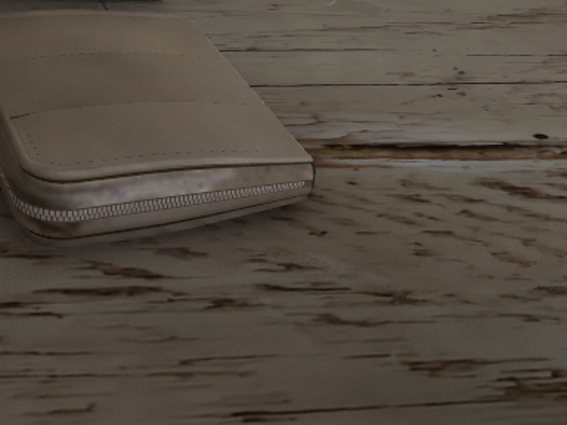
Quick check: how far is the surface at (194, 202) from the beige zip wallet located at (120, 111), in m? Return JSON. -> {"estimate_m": 0.038}
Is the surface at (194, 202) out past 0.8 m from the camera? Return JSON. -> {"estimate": false}
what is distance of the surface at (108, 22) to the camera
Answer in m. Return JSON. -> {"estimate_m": 0.402}
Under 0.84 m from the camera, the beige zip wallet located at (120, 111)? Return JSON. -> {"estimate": true}
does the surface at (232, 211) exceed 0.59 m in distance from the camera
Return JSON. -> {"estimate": false}
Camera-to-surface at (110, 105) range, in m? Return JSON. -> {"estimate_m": 0.345}
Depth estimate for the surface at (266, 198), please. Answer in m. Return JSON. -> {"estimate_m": 0.343}
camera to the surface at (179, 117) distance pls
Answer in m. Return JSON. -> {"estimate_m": 0.347}
